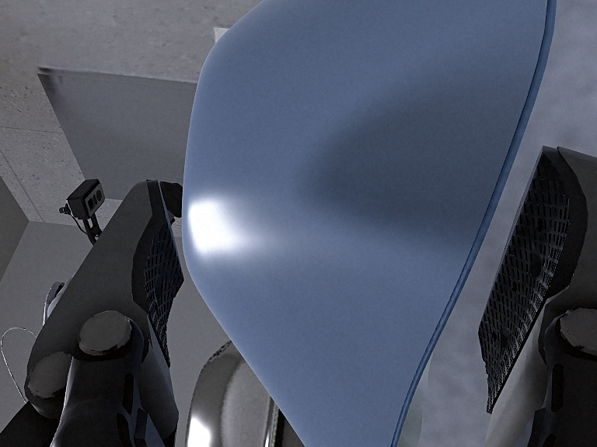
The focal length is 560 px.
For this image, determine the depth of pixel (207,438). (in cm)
I'd estimate 26.9 cm.
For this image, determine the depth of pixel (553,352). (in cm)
I'd estimate 7.6 cm.
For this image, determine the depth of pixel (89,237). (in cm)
I'd estimate 85.5 cm.
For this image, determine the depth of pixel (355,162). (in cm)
I'd estimate 11.4 cm.
